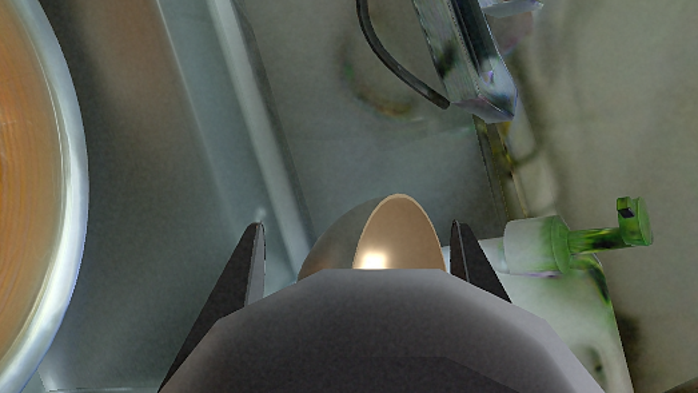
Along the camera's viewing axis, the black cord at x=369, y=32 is 54.7 centimeters out.
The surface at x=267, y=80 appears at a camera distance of 64.9 centimeters.
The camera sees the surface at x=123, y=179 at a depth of 62.1 centimeters.
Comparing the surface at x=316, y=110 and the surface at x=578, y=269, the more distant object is the surface at x=316, y=110.
